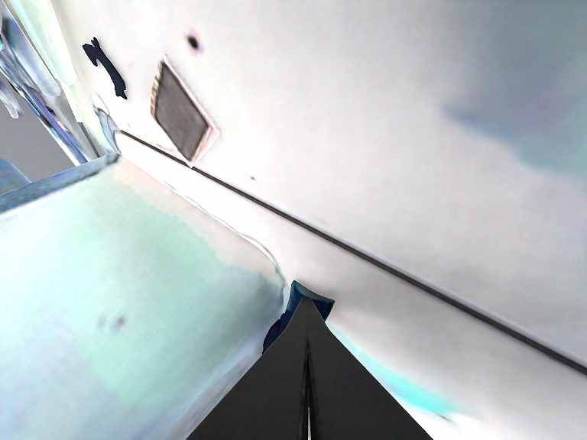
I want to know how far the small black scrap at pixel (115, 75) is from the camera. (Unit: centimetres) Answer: 9.3
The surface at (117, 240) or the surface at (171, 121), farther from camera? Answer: surface at (117, 240)
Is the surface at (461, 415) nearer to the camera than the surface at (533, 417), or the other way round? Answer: surface at (533, 417)
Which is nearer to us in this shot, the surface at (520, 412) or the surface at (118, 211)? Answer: surface at (520, 412)
